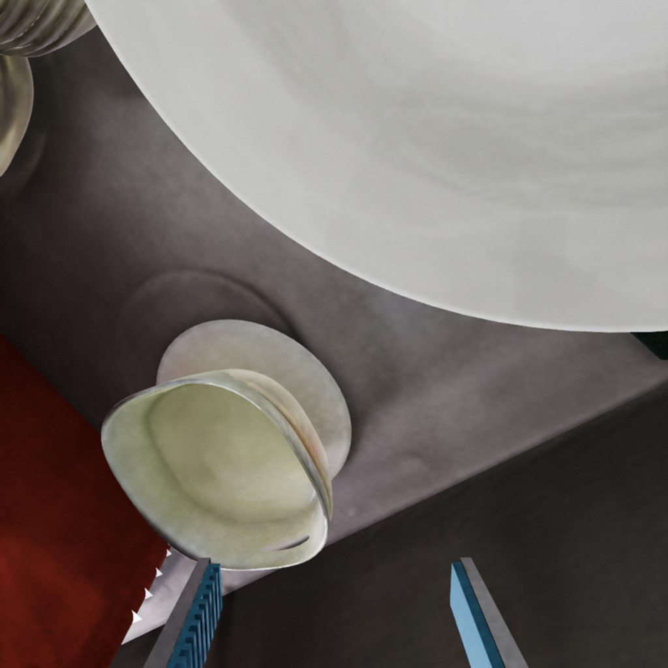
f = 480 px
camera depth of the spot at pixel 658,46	10.0 cm
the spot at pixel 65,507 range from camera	33.7 cm
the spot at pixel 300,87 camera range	11.2 cm
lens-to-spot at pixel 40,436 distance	35.2 cm
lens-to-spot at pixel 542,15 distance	10.3 cm
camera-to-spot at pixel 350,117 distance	11.2 cm
